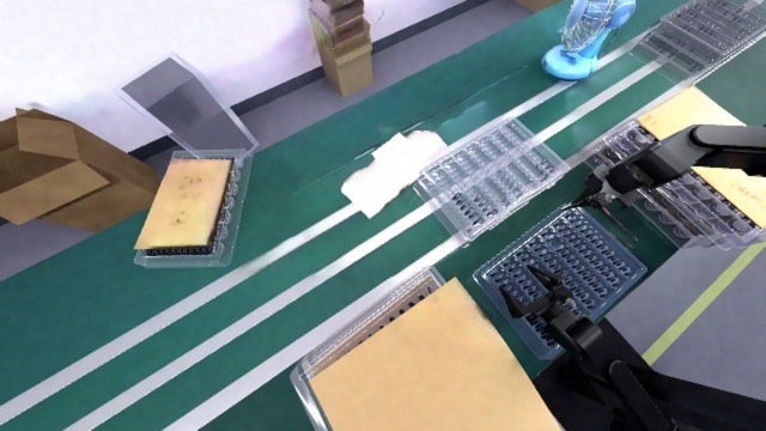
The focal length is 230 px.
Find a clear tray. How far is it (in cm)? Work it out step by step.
Location: (418, 187)
Edge pixels: (414, 183), (466, 246)
Size in the image = √((466 − 414)² + (246 − 183)²) = 82 px
Real size ≈ 27.4 cm
Depth = focal length × real size ÷ size in the image = 230 × 27.4 ÷ 82 = 76.9 cm
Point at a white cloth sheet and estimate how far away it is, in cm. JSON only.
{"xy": [403, 158], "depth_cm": 87.8}
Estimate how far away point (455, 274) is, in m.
0.724
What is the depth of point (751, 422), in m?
0.548
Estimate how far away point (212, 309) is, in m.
0.701
